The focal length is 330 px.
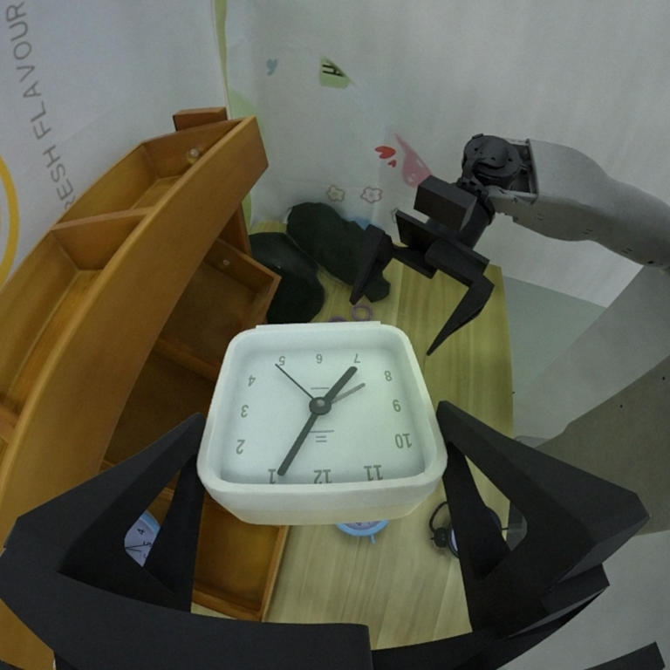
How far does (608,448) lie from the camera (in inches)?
11.71

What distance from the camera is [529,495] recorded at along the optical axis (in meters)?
0.056

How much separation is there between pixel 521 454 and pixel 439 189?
0.214m

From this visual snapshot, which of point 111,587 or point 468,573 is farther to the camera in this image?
point 468,573

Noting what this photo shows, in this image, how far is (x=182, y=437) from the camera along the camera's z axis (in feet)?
0.294

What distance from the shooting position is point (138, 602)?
3.1 cm

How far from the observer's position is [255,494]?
90 mm

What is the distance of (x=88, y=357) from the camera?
0.389 ft

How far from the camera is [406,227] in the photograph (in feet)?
1.043

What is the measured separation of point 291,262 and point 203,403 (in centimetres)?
35.9

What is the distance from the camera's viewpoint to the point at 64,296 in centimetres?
19.7

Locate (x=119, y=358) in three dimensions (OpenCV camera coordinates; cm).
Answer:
(-10.5, 1.1, 13.8)

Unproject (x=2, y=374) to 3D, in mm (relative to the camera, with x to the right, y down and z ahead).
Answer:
(-234, 28, 148)

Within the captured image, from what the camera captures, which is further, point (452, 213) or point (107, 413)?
point (452, 213)

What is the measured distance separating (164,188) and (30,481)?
268mm

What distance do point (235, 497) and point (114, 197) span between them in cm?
27.8

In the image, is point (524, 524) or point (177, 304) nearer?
point (177, 304)
